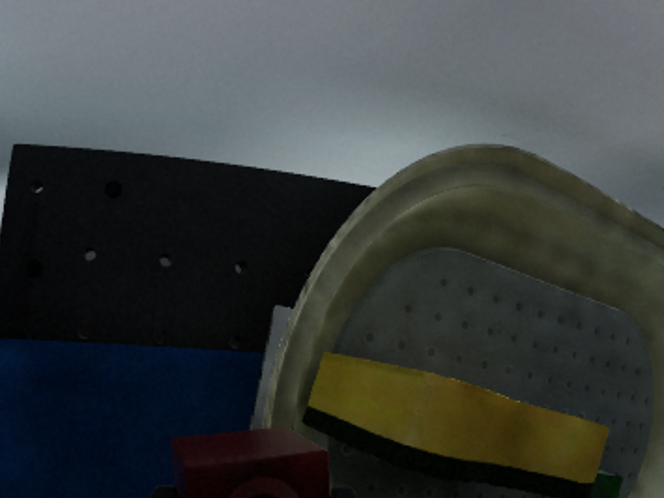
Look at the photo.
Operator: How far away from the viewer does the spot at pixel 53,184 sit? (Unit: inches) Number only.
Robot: 7.4
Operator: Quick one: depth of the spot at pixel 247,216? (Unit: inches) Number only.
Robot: 8.5
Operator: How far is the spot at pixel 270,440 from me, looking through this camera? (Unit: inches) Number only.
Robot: 4.4
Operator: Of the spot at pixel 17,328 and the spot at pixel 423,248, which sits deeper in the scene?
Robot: spot at pixel 423,248
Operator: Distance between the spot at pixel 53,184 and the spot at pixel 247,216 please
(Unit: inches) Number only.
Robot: 3.1
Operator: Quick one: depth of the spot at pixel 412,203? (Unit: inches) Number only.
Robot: 7.7
